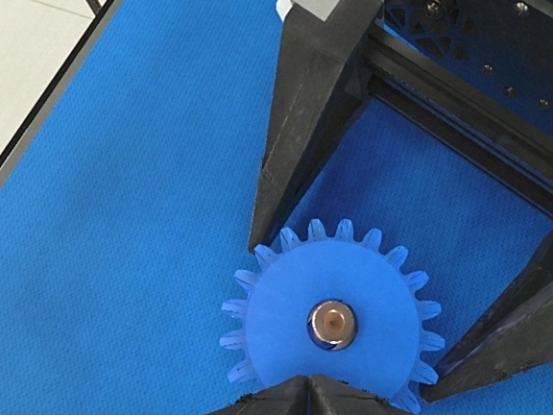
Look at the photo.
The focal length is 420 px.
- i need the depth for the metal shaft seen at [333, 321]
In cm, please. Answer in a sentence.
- The camera is 12.1 centimetres from the metal shaft seen at [333, 321].
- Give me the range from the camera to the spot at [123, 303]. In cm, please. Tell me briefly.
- About 17.2 centimetres.
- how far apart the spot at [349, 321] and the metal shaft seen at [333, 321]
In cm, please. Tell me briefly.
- roughly 0.7 centimetres
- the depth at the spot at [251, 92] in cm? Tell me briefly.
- Somewhere near 20.3 centimetres.
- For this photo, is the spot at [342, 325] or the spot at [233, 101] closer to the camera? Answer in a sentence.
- The spot at [342, 325] is nearer the lens.
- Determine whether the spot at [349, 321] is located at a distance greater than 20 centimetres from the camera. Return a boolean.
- False
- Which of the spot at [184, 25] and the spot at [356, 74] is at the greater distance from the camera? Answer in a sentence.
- The spot at [184, 25] lies farther out.
